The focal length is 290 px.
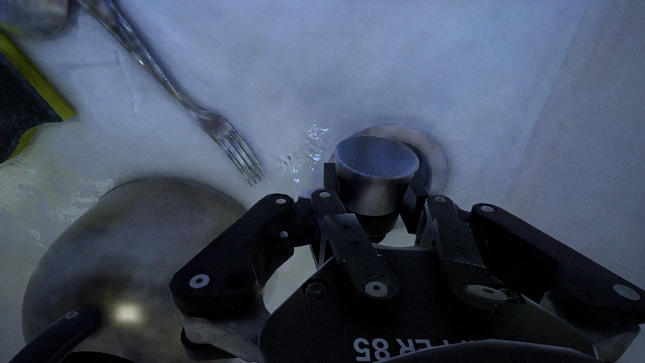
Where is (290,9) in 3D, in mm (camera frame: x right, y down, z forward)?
(-22, -118, 200)

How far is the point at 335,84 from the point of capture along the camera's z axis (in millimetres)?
226

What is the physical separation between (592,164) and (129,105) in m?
0.343

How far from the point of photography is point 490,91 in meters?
0.224

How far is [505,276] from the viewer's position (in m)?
0.115

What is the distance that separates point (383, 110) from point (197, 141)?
16.1cm

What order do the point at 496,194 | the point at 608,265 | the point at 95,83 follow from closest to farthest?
the point at 608,265 → the point at 95,83 → the point at 496,194

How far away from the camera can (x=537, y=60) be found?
210 mm

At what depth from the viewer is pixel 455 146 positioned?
0.826 ft

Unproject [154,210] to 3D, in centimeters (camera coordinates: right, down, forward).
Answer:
(-13.3, 2.3, 23.0)

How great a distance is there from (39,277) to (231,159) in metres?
0.154

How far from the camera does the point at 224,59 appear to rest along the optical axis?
0.715 ft

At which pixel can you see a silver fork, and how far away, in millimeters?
[217,128], 244 millimeters

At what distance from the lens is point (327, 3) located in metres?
0.198

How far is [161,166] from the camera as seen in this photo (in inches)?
10.52

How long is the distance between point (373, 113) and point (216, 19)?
0.134 m

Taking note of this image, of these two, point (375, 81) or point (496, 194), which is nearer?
point (375, 81)

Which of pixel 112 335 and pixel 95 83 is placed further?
pixel 95 83
